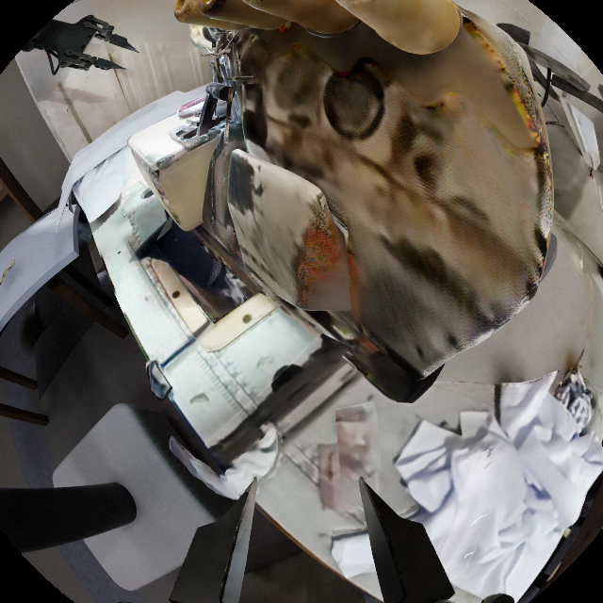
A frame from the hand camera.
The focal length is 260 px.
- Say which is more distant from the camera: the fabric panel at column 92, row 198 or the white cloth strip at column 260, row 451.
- The fabric panel.
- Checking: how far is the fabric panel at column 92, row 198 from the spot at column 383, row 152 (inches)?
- 14.8in.
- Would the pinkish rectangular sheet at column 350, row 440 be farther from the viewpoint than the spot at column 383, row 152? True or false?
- True.
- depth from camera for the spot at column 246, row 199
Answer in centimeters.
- 13.8cm.
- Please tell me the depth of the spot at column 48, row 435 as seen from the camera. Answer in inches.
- 27.6in.
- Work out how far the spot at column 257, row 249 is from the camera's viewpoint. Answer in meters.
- 0.161m.
